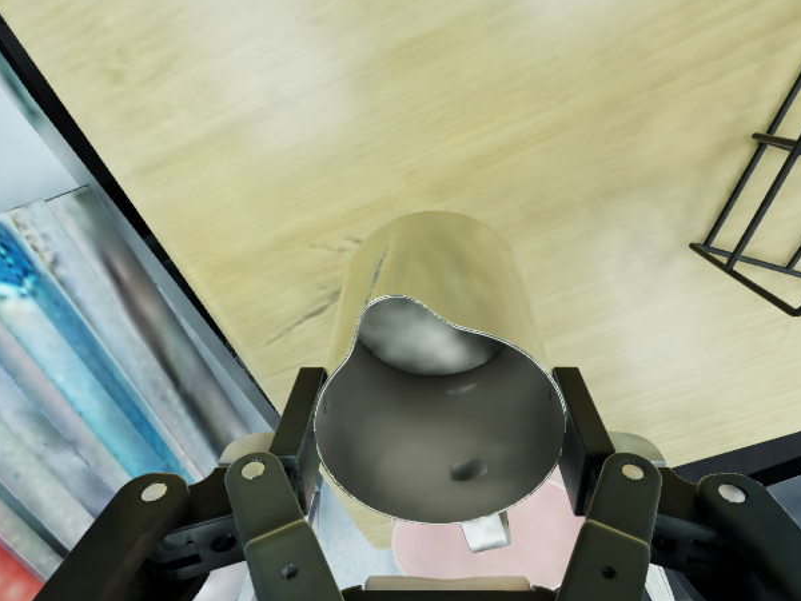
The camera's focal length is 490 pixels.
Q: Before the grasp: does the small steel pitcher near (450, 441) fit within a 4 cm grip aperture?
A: no
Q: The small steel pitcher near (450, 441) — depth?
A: It's about 18.2 cm away.
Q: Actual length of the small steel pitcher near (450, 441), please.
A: My estimate is 10.4 cm.
